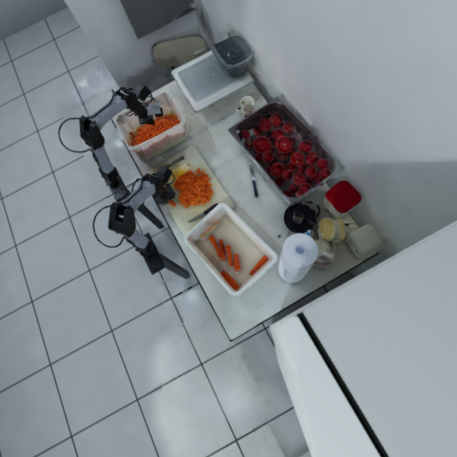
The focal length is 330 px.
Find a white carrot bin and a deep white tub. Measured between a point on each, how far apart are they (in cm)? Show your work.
White carrot bin: pixel (238, 232), depth ≈ 166.6 cm
Deep white tub: pixel (156, 148), depth ≈ 181.4 cm
Offset across the image ≈ 64.2 cm
Depth offset = 181.4 − 166.6 = 14.8 cm
Straight-line distance = √(offset across the image² + depth offset²) = √(64.2² + 14.8²) = 65.9 cm
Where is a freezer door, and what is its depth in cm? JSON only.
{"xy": [327, 417], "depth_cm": 56.6}
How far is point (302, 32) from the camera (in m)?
1.28
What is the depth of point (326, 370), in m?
0.59
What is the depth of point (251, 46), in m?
1.80
